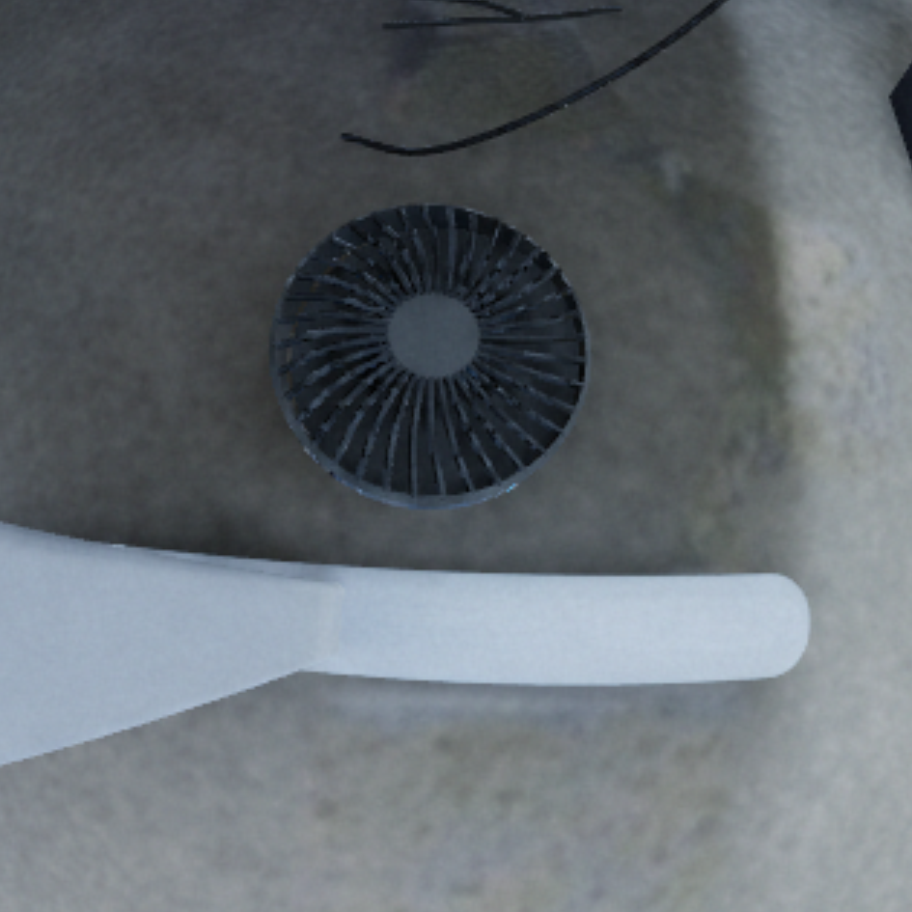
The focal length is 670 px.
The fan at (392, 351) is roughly 20.6 centimetres across.
